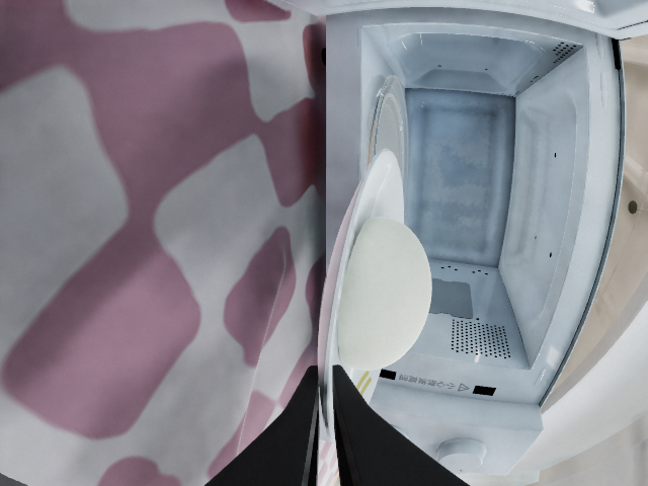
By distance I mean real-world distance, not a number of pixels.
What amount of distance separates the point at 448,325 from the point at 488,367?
0.073m

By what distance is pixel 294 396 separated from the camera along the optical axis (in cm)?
7.4

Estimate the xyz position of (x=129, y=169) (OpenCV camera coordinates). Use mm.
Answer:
(-76, -29, 93)

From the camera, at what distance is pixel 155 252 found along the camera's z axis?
0.364 ft

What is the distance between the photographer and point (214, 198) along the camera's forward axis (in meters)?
0.142

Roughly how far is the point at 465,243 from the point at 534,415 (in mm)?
305

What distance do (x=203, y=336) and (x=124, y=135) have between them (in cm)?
10.8

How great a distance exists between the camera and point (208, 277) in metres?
0.144

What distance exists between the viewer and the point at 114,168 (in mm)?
87

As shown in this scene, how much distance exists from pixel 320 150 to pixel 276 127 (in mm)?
76

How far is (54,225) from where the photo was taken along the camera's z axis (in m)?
0.067

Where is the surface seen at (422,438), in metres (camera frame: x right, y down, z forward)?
(0.098, 0.195, 0.232)

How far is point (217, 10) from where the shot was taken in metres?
0.111

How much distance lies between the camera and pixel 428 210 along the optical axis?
0.458 metres

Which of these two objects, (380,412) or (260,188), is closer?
(260,188)

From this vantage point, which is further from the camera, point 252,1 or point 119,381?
point 252,1

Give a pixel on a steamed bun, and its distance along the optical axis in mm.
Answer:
(385, 247), 128 mm

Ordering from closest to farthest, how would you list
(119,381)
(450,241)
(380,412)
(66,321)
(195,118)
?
(66,321), (119,381), (195,118), (380,412), (450,241)
